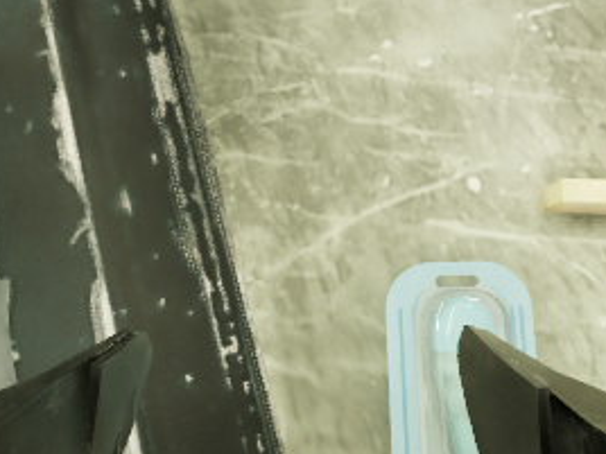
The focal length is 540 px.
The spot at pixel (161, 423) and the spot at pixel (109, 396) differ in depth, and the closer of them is the spot at pixel (109, 396).
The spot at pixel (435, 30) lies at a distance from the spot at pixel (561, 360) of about 18.9 centimetres.
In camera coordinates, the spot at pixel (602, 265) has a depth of 27.5 centimetres.
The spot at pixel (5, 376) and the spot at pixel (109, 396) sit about 19.5 centimetres from each other.
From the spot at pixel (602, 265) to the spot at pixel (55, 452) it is 26.6 centimetres.
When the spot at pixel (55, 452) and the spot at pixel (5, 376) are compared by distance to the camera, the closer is the spot at pixel (55, 452).
